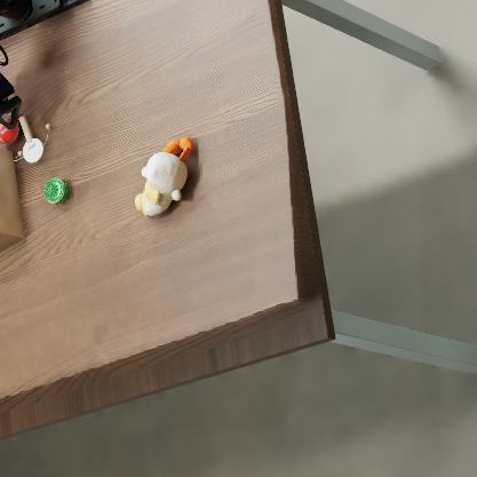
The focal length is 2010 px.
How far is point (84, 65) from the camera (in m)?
3.997
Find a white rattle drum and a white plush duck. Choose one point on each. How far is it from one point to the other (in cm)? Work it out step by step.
White rattle drum: pixel (34, 146), depth ≈ 402.1 cm
White plush duck: pixel (168, 181), depth ≈ 374.4 cm
Offset across the image ≈ 28.3 cm
Depth offset = 402.1 − 374.4 = 27.7 cm
Total distance = √(offset across the image² + depth offset²) = √(28.3² + 27.7²) = 39.6 cm
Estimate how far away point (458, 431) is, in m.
4.221
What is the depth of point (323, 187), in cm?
453.1
